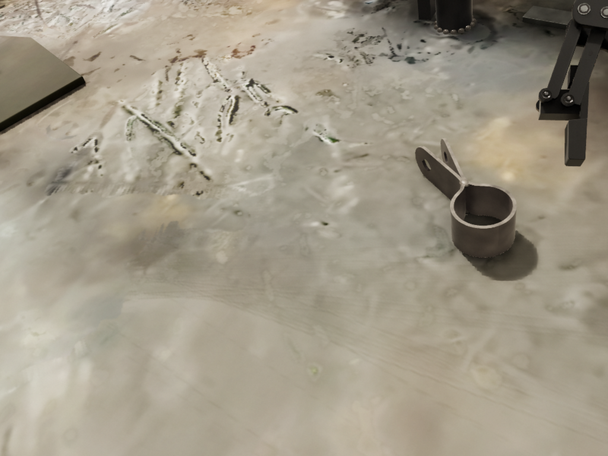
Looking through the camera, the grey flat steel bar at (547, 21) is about 20.6 inches away.
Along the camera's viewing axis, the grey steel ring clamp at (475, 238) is 14.1 inches out.
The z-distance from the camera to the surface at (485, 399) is 12.2 inches.
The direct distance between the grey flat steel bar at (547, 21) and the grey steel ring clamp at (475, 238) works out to 10.3 inches.
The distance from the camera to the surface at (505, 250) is 14.5 inches.
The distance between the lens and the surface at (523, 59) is 19.7 inches.
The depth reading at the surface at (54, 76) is 24.3 inches.
